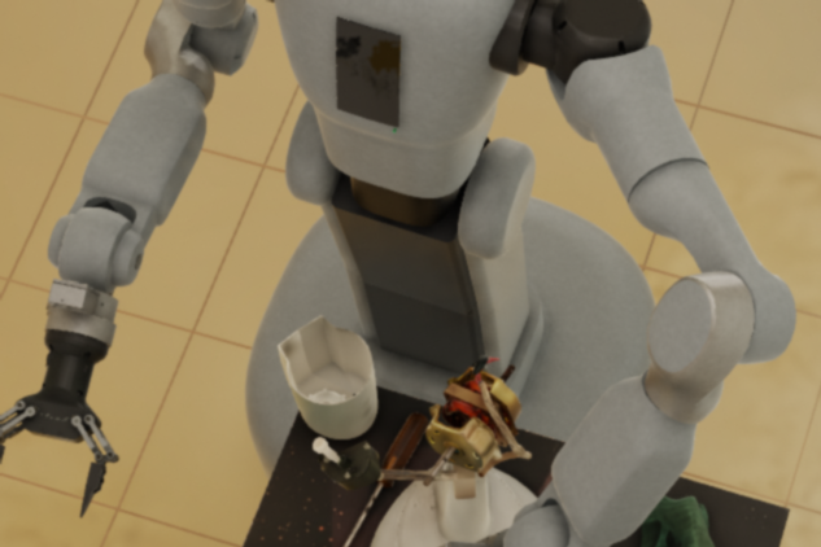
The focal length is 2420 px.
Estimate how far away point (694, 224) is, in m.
2.330
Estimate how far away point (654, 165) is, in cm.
234.7
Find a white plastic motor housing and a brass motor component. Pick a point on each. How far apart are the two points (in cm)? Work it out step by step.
White plastic motor housing: at (313, 370), depth ≈ 287.8 cm
Brass motor component: at (497, 389), depth ≈ 251.2 cm
Offset in the image plane ≈ 21.9 cm
Depth offset = 287.8 - 251.2 = 36.6 cm
Straight-line distance = sqrt(offset in the image plane^2 + depth offset^2) = sqrt(21.9^2 + 36.6^2) = 42.7 cm
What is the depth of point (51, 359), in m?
2.630
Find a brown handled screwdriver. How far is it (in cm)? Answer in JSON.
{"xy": [411, 428], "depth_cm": 283.7}
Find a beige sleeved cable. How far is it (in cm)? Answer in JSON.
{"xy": [515, 453], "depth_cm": 250.2}
